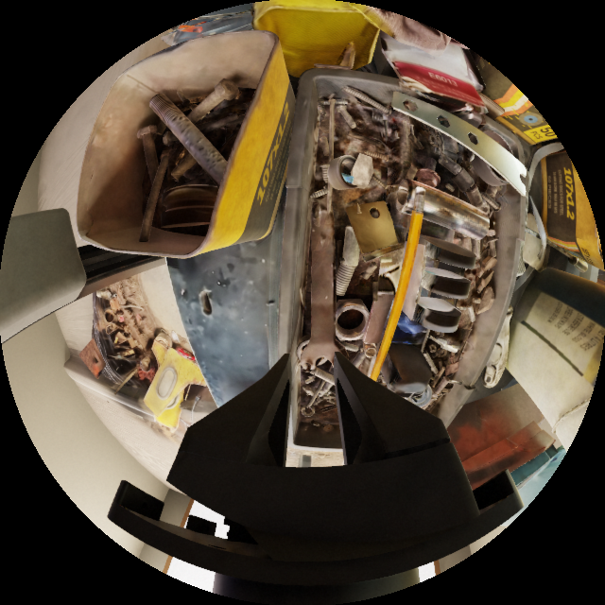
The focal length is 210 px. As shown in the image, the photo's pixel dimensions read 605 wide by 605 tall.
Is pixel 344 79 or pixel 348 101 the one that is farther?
pixel 348 101

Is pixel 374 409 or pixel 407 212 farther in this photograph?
pixel 407 212

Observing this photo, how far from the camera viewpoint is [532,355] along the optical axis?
0.13 m

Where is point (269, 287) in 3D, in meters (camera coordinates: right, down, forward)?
(-0.031, -0.014, 0.196)

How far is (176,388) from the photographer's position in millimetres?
1261

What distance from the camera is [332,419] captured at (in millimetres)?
242

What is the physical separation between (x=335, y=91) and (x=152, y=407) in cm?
192.6

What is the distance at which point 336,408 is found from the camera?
236 mm

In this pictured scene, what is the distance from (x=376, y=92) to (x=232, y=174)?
5.83 inches

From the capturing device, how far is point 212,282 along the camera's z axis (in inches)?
7.81

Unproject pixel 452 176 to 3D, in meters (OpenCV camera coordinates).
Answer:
(0.127, -0.107, 0.123)

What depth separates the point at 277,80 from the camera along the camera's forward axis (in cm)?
6.1

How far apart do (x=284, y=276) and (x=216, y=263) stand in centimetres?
8.3

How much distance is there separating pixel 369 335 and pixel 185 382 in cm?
151.7

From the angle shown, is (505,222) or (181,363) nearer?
(505,222)

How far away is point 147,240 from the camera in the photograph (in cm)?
10.9

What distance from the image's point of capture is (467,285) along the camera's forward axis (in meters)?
0.11

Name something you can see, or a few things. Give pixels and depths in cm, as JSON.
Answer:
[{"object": "rusty spanner", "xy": [322, 264], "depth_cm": 16.3}, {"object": "shiny metal cylinder", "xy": [453, 209], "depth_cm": 11.6}, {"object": "long rusty bolt", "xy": [191, 141], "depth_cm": 9.9}]
